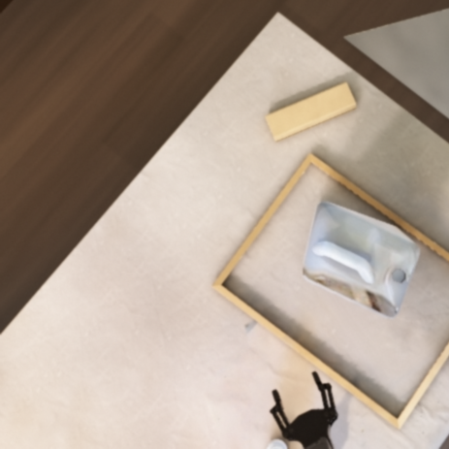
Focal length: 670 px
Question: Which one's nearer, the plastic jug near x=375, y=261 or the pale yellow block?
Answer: plastic jug

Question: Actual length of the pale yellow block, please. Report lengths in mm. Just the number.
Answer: 173

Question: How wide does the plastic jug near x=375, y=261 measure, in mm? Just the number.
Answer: 177

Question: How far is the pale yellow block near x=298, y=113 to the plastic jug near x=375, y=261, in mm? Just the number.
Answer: 364

